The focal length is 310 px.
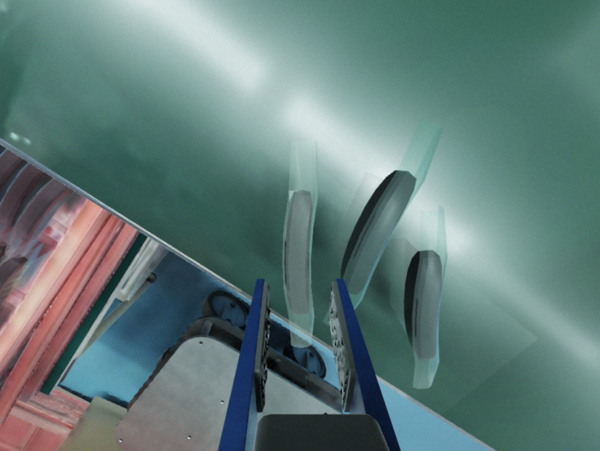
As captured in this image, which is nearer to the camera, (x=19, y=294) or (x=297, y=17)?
(x=297, y=17)

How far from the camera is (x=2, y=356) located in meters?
0.38

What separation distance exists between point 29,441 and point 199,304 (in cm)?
82.7

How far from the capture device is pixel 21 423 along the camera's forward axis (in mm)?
1078

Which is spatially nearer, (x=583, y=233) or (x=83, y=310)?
(x=583, y=233)

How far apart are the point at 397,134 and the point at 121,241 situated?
0.46m

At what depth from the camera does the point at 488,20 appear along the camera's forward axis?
8.24 inches

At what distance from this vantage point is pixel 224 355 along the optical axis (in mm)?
783

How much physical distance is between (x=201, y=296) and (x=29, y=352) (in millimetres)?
674

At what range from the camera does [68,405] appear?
1176 millimetres

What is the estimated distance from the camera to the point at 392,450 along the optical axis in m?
0.08

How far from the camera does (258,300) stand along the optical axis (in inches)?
5.33

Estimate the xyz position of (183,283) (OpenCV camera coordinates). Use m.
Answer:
(-0.435, 0.215, 1.113)

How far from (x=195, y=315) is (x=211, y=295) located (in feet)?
0.64

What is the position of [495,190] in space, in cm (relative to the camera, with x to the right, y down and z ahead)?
(15.3, -2.7, 24.7)

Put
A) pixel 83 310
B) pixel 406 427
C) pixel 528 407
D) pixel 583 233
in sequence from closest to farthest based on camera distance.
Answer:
pixel 583 233
pixel 528 407
pixel 83 310
pixel 406 427

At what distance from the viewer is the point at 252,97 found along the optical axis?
0.22 m

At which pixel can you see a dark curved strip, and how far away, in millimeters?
[63, 202], 297 millimeters
